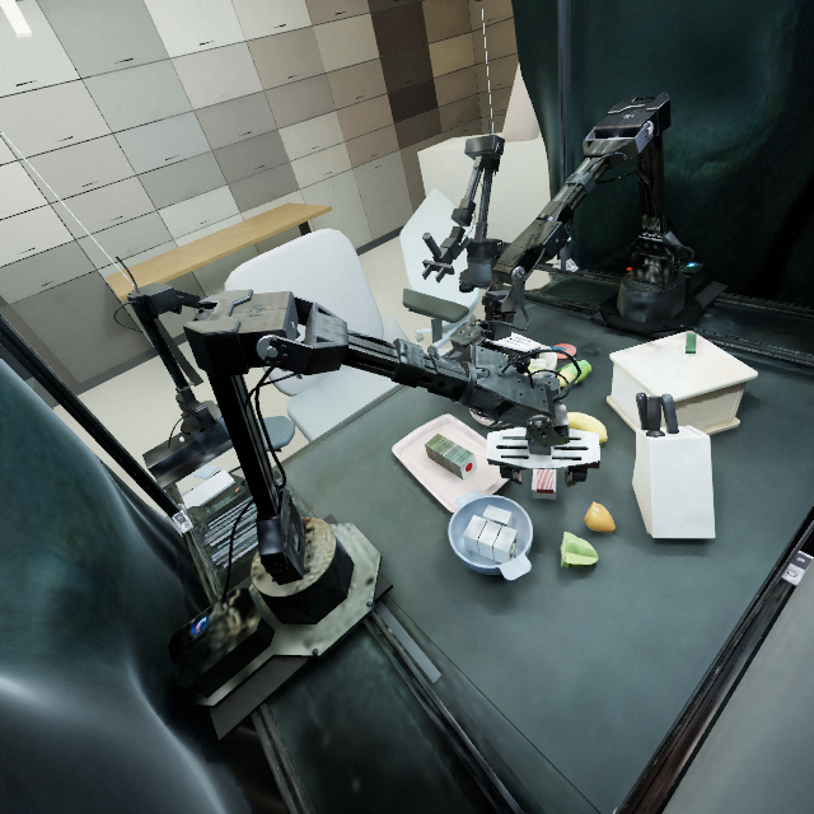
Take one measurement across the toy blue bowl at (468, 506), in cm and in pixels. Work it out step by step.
Physical size: about 12.1 cm
Edges: (449, 522), (531, 545)
Apparent size = sqrt((531 - 449)^2 + (545 - 522)^2) = 85 px
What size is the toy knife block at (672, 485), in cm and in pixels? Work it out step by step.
Physical size: about 14.0 cm
Edges: (669, 433), (675, 538)
Apparent size = sqrt((675 - 669)^2 + (538 - 433)^2) = 105 px
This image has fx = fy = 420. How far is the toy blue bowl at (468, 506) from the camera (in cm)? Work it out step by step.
Distance = focal length * physical size / apparent size = 420 * 12.1 / 85 = 59.8 cm
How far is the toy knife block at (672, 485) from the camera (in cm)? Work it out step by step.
Distance = focal length * physical size / apparent size = 420 * 14.0 / 105 = 56.0 cm
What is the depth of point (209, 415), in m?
0.905
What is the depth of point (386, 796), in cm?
44.4
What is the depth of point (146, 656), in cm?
56.5
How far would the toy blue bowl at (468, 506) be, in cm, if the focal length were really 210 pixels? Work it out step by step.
Distance = focal length * physical size / apparent size = 210 * 12.1 / 85 = 29.9 cm
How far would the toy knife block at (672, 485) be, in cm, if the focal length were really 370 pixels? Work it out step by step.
Distance = focal length * physical size / apparent size = 370 * 14.0 / 105 = 49.3 cm
